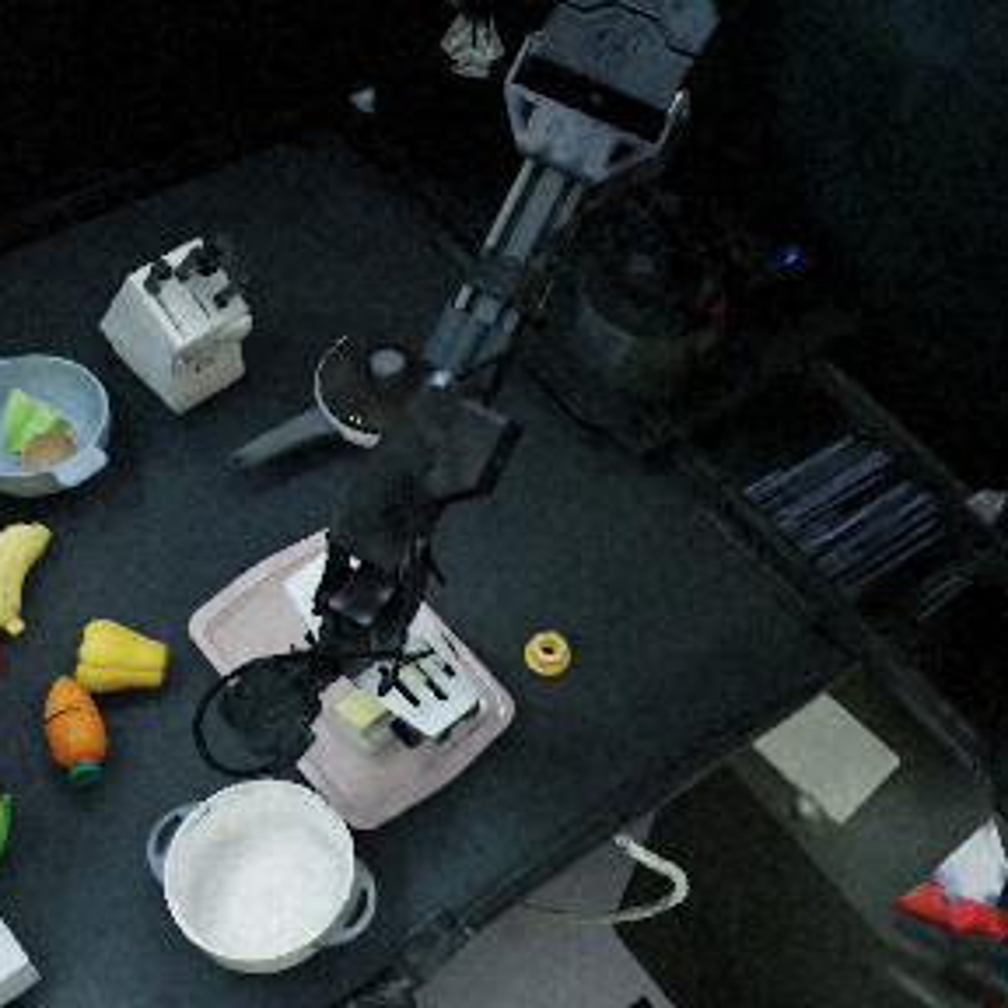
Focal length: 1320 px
The estimated width of the pot at x=281, y=841 is 4.6 inches.
The distance of the pot at x=281, y=841 from the green toy food at x=15, y=432 is about 15.6 inches.
Between the pot at x=281, y=841 and the green toy food at x=15, y=432, the more distant from the lens is the green toy food.
The distance between the lens and the white toy knife block at x=162, y=344 is 40.2 inches.
